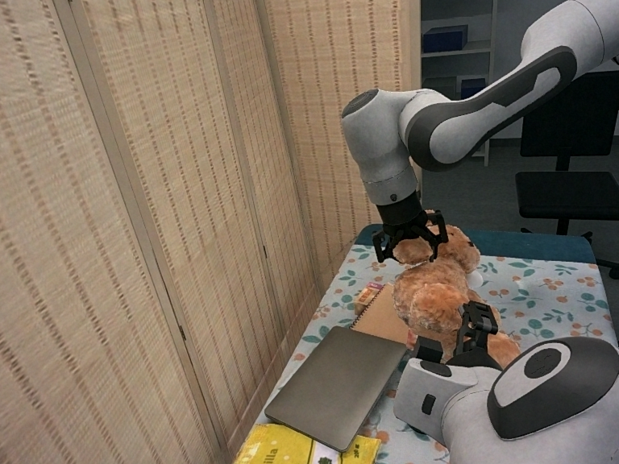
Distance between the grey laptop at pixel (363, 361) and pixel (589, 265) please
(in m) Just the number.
0.745
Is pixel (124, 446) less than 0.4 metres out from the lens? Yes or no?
no
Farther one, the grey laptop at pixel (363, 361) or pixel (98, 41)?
grey laptop at pixel (363, 361)
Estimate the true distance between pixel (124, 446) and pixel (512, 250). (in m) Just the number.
1.175
